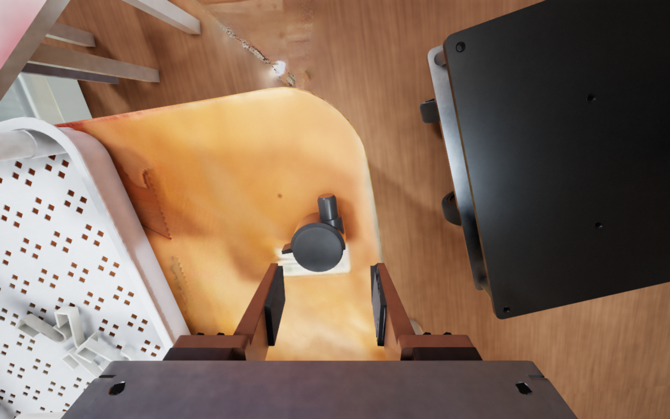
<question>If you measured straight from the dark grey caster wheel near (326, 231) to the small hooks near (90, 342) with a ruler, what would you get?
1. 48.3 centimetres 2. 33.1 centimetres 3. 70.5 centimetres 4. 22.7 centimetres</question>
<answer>4</answer>
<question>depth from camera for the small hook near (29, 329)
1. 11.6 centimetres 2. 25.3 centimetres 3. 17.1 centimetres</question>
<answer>2</answer>
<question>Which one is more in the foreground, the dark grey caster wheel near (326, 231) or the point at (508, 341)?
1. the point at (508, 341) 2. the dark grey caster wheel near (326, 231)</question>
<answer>2</answer>
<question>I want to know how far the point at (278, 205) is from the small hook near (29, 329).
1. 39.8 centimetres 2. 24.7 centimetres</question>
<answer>2</answer>
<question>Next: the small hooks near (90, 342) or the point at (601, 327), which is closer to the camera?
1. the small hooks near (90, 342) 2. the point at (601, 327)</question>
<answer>1</answer>
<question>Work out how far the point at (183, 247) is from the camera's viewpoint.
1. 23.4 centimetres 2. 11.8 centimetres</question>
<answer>1</answer>
